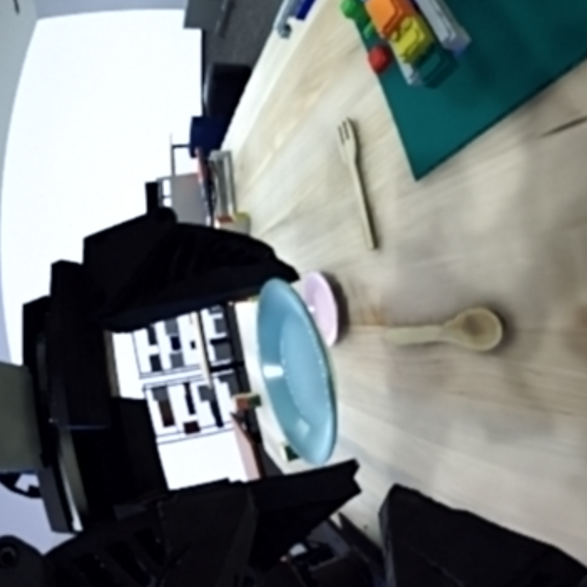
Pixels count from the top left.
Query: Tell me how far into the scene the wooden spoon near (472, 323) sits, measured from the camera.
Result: 179 millimetres
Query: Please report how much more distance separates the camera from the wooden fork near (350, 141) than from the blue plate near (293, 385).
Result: 99 millimetres
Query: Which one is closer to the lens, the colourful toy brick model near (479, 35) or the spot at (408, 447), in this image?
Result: the colourful toy brick model near (479, 35)
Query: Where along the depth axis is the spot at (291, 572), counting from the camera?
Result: 313 millimetres
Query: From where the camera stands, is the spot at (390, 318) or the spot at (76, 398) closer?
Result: the spot at (76, 398)
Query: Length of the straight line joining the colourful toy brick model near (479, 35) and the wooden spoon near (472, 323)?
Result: 160 millimetres
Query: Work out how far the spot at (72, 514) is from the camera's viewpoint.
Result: 103 millimetres
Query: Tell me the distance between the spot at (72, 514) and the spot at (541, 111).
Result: 266 millimetres
